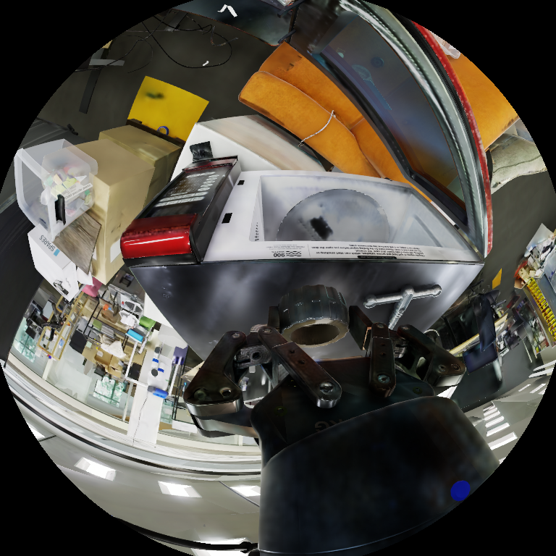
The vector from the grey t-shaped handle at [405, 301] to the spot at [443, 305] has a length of 120 millimeters.
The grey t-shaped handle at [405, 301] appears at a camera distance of 221 millimeters.
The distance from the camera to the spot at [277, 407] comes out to 65 millimeters.
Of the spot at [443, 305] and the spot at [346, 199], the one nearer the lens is the spot at [443, 305].
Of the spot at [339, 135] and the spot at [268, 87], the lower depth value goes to the spot at [268, 87].
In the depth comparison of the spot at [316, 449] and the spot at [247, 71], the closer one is the spot at [316, 449].
